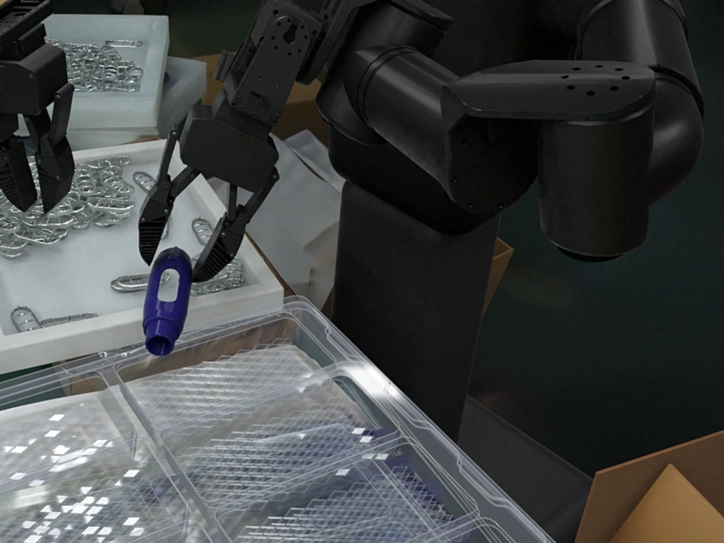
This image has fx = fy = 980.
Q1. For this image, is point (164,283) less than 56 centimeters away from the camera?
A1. No

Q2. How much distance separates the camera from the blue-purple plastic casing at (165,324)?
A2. About 82.1 centimeters

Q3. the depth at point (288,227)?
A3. About 201.6 centimeters

